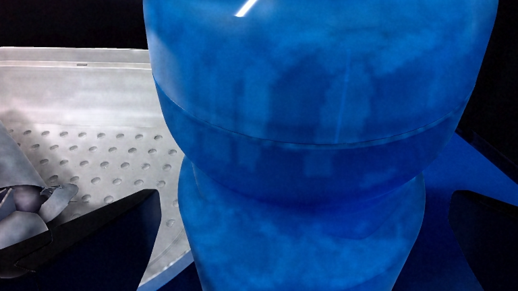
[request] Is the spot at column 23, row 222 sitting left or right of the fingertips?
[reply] Left
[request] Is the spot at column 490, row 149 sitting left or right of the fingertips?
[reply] Right
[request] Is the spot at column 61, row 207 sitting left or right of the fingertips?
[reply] Left
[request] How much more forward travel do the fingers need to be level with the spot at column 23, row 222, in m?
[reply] ~0.074 m
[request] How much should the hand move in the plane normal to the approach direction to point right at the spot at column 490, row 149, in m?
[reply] 0.160 m right, 0.044 m down
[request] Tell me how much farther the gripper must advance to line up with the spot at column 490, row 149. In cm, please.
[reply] ~17.5 cm
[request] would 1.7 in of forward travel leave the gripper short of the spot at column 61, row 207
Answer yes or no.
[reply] Yes
